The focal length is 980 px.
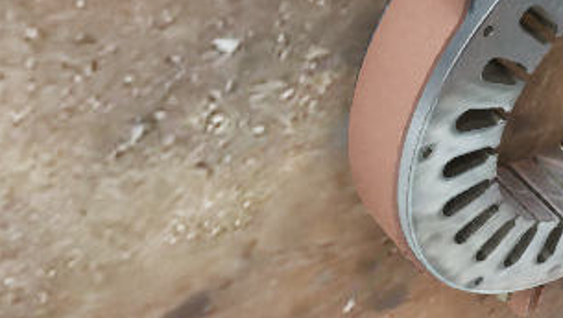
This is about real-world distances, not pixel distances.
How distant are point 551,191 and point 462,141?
0.236 feet

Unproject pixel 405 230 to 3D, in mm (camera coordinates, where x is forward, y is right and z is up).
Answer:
(259, 33, -19)

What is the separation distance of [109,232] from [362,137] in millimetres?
68

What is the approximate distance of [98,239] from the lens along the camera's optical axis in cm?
24.4

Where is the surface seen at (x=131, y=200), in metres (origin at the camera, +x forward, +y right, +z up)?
(0.241, -0.036, -0.010)

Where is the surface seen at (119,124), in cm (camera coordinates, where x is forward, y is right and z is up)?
(22.4, -3.7, 0.8)

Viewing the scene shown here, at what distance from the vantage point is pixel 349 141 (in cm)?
25.9

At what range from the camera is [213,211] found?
0.26m

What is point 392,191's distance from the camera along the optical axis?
24.7 centimetres

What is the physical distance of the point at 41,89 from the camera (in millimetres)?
208

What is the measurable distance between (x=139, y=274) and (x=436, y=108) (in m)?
0.09

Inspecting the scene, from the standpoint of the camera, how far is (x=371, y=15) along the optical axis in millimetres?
242

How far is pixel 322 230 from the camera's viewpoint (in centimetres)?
28.5

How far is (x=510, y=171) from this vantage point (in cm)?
30.9

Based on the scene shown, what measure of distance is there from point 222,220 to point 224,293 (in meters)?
0.03

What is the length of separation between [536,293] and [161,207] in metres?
0.14

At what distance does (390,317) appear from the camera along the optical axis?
1.093 ft
